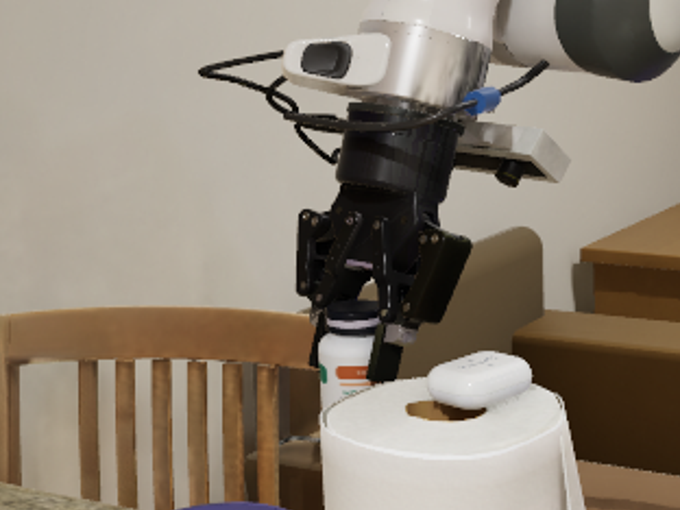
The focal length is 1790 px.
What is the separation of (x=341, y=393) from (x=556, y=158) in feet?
0.700

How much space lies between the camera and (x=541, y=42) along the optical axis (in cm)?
118.1

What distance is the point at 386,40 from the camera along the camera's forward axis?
113.4cm

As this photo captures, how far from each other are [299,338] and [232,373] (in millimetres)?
104

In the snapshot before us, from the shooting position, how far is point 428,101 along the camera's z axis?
112.9 centimetres

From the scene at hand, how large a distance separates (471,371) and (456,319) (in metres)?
2.090

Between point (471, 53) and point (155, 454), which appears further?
point (155, 454)

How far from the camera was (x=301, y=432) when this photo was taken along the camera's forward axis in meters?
2.739

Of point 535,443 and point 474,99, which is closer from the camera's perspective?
point 535,443

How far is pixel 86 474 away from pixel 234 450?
191 millimetres

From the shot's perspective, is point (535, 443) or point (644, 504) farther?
point (644, 504)

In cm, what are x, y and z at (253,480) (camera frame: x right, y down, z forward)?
(-12.8, 33.7, 267.4)

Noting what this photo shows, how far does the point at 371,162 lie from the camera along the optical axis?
114.0 cm

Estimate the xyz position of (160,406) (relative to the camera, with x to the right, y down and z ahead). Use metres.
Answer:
(-0.215, 0.181, 2.146)

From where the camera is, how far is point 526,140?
3.875ft

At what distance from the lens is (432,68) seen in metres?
1.129

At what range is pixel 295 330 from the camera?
2071 mm
